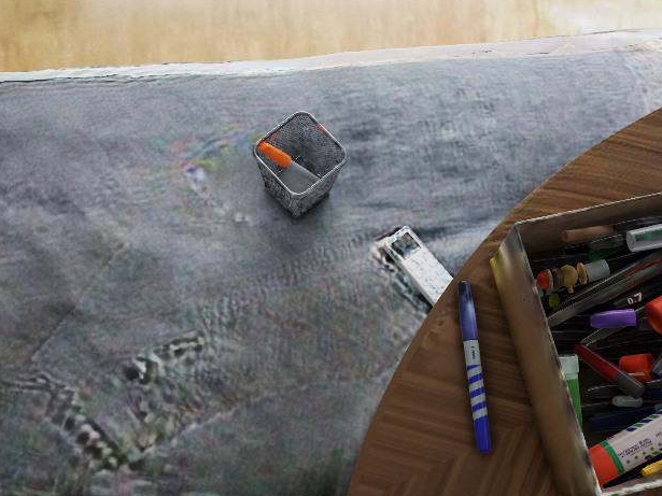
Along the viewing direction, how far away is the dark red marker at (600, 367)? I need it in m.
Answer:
0.70 m.
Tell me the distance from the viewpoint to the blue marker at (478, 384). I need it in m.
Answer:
0.73 m.
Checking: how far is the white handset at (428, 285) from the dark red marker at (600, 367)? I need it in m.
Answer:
0.55 m.
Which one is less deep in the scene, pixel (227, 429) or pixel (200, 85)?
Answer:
Pixel (227, 429).
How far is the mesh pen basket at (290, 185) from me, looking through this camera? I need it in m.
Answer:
1.30 m.
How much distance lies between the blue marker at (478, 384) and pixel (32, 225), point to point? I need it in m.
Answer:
0.77 m.
